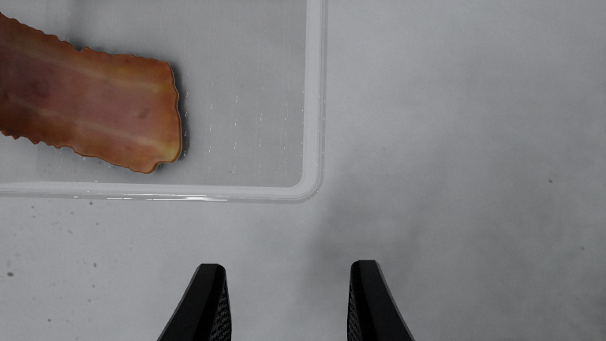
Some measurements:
1. Need depth of the bacon slice from the camera.
23.2 cm
2. Looking at the image, is the bacon slice situated on the gripper's left or right?
left
3. Hey, is the hand aimed at point (431, 78) to within about 4 cm? Answer yes or no.
no
4. Current distance from fingertips to point (557, 241)?
15.2 cm
5. Please report the distance between the fingertips and point (18, 113).
15.0 cm
6. What forward advance puts the fingertips level with point (431, 78)?
12.8 cm
